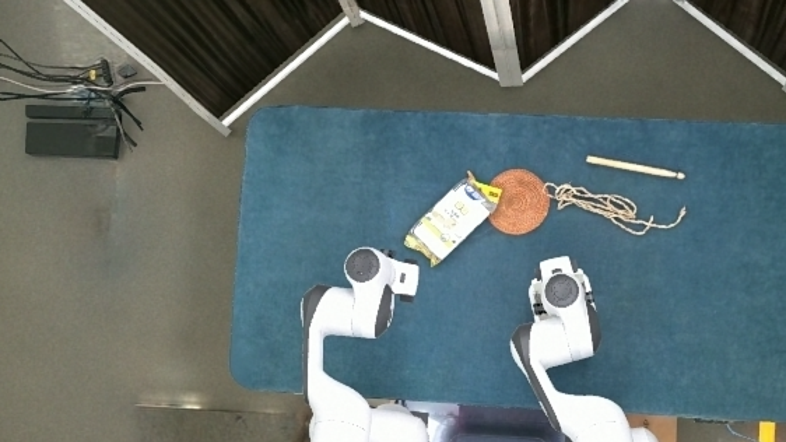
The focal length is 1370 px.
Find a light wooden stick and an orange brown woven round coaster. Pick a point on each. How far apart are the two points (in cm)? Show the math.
Light wooden stick: at (611, 164), depth ≈ 328.7 cm
Orange brown woven round coaster: at (518, 217), depth ≈ 330.7 cm
Difference across the image ≈ 25.7 cm
Depth difference = 330.7 - 328.7 = 2.0 cm
Distance = √(difference across the image² + depth difference²) = √(25.7² + 2.0²) = 25.8 cm
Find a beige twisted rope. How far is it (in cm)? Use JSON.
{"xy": [623, 216], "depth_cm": 328.2}
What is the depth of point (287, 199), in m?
3.38
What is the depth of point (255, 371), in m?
3.34
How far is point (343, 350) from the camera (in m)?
3.32
